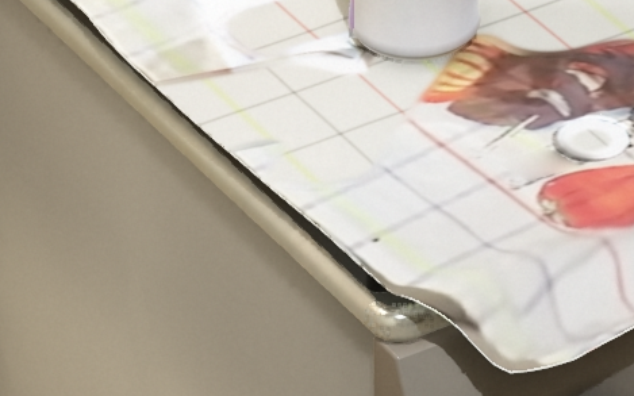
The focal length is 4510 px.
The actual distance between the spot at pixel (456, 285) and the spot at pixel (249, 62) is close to 0.2 m.
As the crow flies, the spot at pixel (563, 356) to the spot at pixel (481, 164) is 0.1 m.
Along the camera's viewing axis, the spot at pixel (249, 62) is 2.2 m out.
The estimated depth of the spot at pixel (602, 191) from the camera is 2.1 m.
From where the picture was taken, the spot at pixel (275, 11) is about 2.2 m away.
